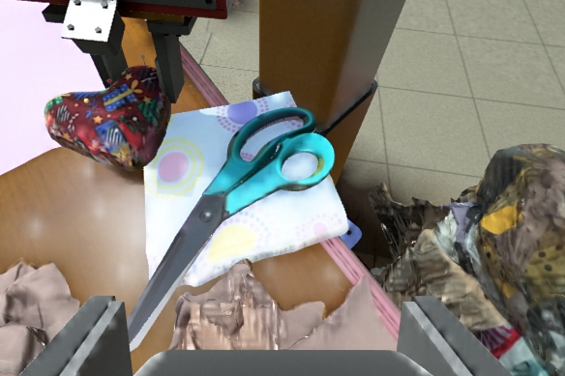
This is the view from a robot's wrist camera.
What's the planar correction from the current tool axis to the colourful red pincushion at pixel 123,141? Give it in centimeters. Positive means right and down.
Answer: -9.4, -4.0
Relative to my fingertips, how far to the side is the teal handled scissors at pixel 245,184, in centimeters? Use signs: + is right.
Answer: -1.0
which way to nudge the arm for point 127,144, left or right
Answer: left
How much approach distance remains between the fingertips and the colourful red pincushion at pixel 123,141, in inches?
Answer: 6.0
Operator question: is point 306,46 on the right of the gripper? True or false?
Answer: True
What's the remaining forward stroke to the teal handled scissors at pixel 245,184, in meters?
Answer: 0.167
